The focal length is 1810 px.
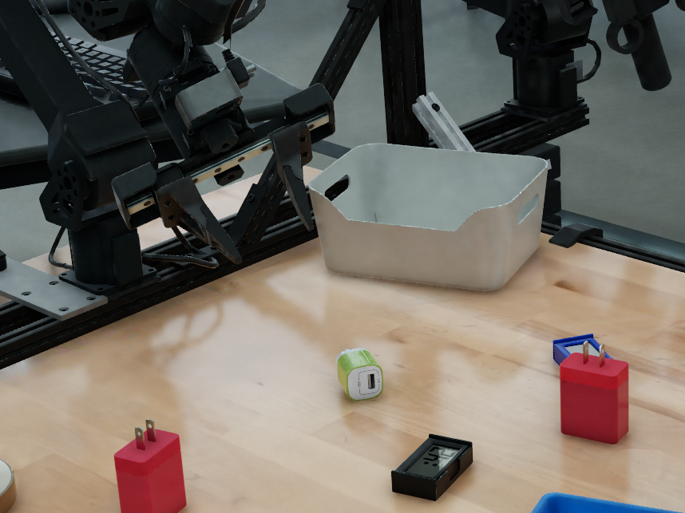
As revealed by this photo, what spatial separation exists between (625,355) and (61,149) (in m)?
0.501

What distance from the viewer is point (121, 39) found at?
7.381ft

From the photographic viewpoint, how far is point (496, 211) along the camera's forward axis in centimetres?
153.8

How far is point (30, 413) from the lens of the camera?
1412mm

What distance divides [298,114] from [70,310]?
296 mm

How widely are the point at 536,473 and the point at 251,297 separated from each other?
0.406 m

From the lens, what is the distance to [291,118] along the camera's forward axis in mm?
1396

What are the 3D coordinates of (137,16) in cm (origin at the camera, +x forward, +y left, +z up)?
(140.6, 15.9, 18.7)

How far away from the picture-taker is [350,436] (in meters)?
1.344

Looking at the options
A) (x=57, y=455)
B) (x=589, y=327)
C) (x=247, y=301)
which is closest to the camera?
(x=57, y=455)

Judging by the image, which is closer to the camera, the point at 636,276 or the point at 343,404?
the point at 343,404

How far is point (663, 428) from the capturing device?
1.325 m

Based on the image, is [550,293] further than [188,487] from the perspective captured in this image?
Yes

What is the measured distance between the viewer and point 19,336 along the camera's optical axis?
1502 mm

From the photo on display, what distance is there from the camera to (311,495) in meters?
1.264

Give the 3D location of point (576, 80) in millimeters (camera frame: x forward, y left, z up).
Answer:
(1952, -253, 190)

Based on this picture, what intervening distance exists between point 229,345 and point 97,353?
0.365ft
